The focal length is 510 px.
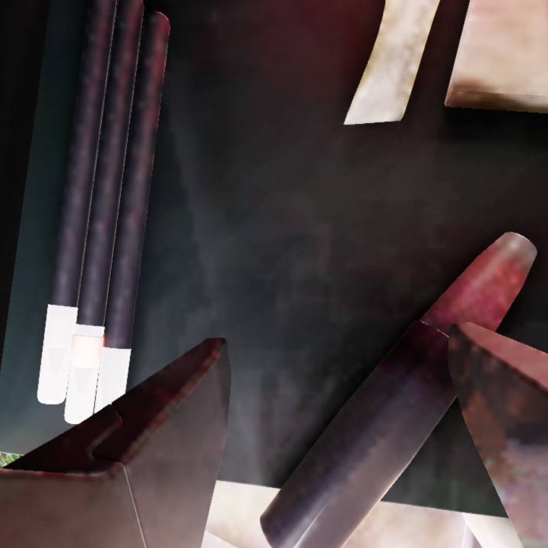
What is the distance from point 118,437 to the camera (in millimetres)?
66

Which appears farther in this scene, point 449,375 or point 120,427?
point 449,375

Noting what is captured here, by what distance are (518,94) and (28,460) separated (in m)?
0.15

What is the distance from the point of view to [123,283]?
0.16m

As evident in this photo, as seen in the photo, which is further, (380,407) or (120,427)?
(380,407)

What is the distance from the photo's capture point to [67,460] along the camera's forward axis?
0.06m

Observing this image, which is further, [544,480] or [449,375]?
[449,375]

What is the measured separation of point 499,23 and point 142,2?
0.11 metres

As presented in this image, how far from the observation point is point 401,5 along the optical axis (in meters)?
0.14

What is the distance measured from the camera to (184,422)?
7.9 centimetres

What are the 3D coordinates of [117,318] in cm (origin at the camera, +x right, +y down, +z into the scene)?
(-4.7, 1.4, 15.4)

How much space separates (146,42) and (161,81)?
12mm

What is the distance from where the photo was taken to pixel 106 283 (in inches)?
6.28

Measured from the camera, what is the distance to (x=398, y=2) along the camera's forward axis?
0.14 metres

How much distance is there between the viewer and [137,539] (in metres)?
0.06

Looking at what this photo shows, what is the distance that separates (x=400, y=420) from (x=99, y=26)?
0.491 feet

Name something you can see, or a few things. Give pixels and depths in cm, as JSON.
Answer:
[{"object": "cream box", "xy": [509, 53], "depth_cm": 15.1}, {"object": "makeup pencil", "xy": [106, 216], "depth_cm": 16.0}, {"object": "red-tipped tube", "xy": [419, 393], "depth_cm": 13.0}]

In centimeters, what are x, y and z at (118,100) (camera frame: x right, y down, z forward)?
(-4.8, -5.3, 16.4)
